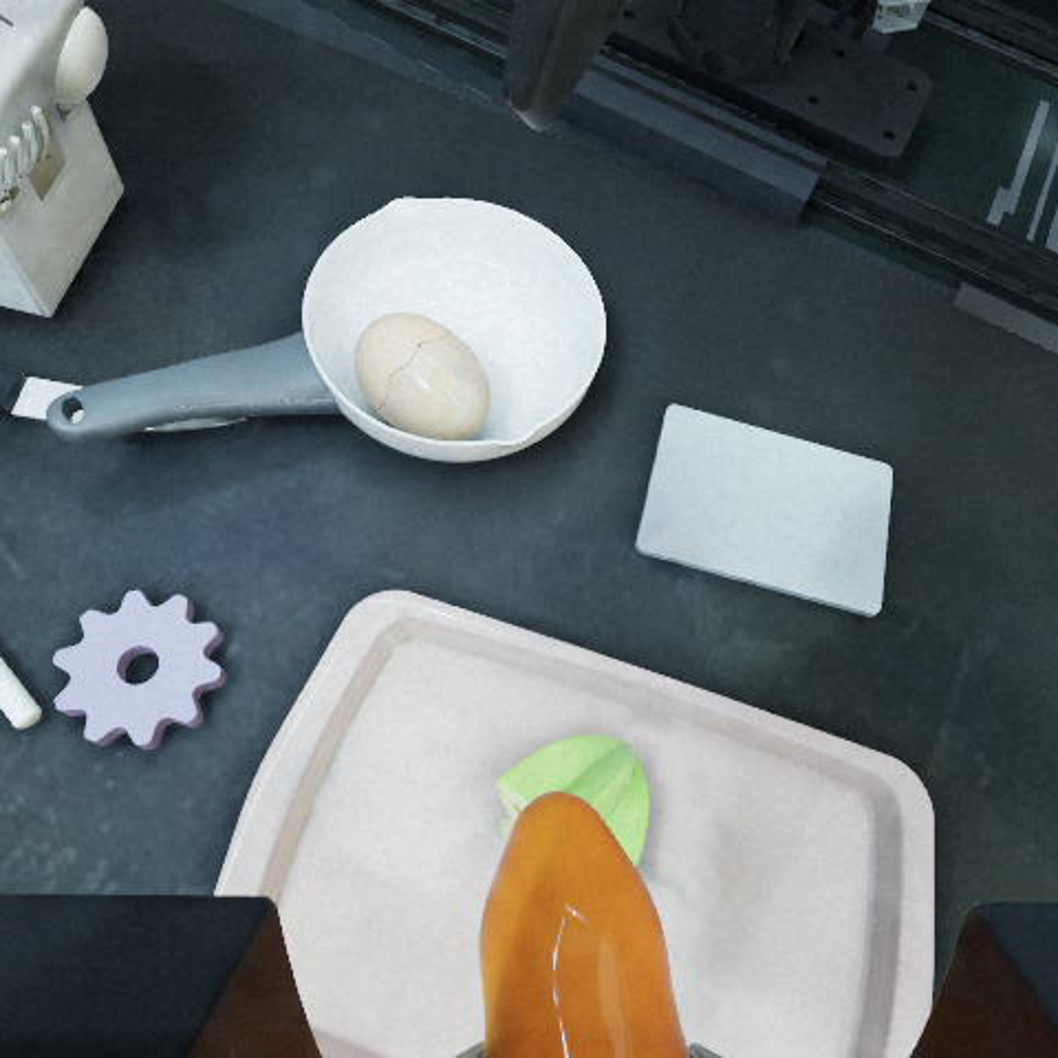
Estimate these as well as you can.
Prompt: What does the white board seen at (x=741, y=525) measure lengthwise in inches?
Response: 4

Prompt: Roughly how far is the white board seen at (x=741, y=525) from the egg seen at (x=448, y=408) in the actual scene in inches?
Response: 5

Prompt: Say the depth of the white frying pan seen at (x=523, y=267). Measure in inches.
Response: 15

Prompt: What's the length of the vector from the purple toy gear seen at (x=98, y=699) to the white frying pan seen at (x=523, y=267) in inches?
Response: 9

